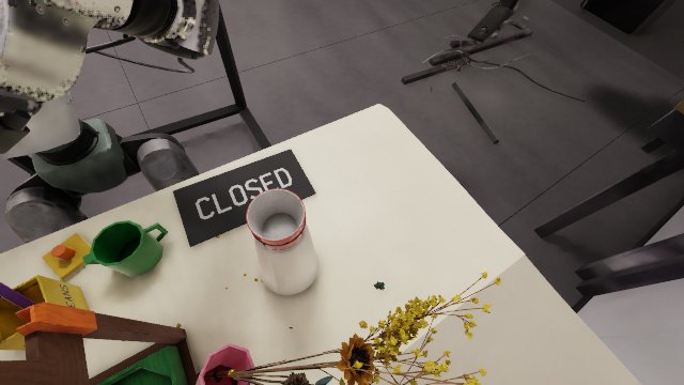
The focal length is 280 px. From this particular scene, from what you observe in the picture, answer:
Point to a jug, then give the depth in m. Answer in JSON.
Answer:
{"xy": [108, 250], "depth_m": 0.367}

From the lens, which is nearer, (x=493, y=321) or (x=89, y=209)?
(x=493, y=321)

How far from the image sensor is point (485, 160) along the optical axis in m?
1.564

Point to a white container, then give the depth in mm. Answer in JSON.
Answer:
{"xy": [269, 222], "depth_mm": 290}

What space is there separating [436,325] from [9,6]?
47.0 centimetres

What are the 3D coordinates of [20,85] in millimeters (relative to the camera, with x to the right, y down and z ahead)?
(-176, -59, 152)

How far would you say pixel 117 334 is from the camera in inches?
8.96

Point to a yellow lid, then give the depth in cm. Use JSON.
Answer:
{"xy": [66, 253], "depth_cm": 36.6}

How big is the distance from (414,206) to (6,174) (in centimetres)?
182.7

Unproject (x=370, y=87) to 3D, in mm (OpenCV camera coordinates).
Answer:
(182, -677, 1785)

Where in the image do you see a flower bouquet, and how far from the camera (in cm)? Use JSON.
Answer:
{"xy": [353, 356], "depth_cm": 20.4}

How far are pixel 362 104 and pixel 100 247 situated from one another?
1.541 metres

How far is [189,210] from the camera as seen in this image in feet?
1.413

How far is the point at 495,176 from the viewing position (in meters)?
1.513

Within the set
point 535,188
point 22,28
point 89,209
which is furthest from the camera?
point 535,188

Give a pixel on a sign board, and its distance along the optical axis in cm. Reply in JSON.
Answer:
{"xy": [211, 200], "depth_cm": 44.2}

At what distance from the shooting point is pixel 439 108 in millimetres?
1745

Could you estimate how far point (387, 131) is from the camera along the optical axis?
1.823 ft

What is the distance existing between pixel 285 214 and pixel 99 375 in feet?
0.935

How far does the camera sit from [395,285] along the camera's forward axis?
0.406 meters

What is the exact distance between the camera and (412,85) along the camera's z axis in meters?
1.834

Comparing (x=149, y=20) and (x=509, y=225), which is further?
(x=509, y=225)
